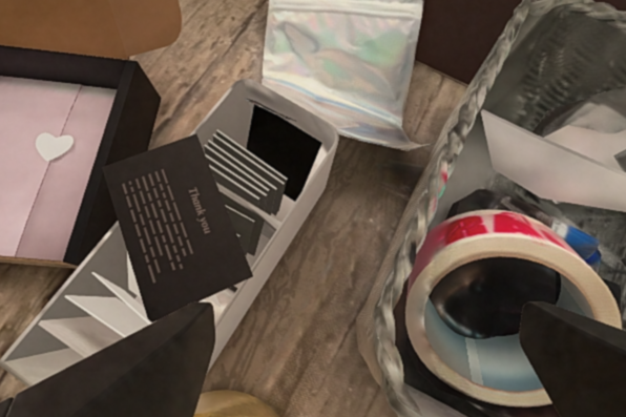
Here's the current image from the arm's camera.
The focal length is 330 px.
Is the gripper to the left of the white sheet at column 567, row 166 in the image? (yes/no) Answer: yes
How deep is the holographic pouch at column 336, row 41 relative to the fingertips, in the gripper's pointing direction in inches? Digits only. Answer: 10.2
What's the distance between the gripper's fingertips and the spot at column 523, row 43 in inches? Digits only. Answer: 10.0
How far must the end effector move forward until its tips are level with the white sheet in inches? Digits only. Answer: 3.8
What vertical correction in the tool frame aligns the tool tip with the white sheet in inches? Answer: up by 0.9
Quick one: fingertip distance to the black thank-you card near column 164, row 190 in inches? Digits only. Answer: 5.9
